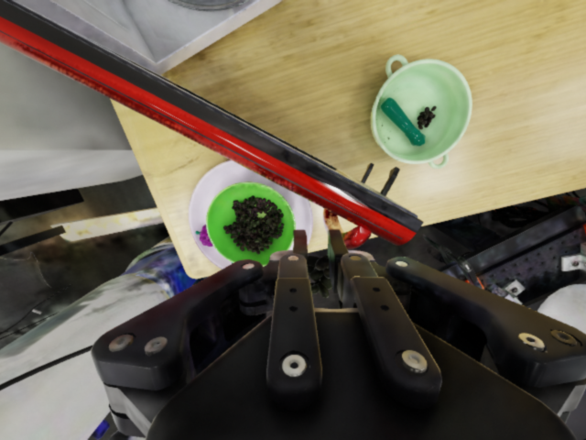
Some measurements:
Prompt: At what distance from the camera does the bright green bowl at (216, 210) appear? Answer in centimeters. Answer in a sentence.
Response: The camera is separated from the bright green bowl at (216, 210) by 45.7 centimeters.

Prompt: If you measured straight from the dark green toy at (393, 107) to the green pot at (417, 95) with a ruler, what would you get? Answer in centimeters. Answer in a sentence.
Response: A straight line from the dark green toy at (393, 107) to the green pot at (417, 95) would be 6.1 centimeters long.

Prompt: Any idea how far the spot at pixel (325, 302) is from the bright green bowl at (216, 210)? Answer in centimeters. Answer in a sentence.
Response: The Euclidean distance from the spot at pixel (325, 302) to the bright green bowl at (216, 210) measures 122.0 centimeters.

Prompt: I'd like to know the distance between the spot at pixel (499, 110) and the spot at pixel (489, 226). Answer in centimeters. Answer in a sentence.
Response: The vector from the spot at pixel (499, 110) to the spot at pixel (489, 226) has a length of 116.0 centimeters.

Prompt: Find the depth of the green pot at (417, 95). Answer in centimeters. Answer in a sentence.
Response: Measured from the camera, the green pot at (417, 95) is 43.3 centimeters away.

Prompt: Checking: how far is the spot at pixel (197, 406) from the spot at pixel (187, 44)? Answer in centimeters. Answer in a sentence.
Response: The 3D distance between the spot at pixel (197, 406) and the spot at pixel (187, 44) comes to 46.7 centimeters.

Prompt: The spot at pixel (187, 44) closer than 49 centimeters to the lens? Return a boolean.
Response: true

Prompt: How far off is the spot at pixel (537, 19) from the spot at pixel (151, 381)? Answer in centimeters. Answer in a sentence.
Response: The estimated distance from the spot at pixel (537, 19) to the spot at pixel (151, 381) is 65.8 centimeters.

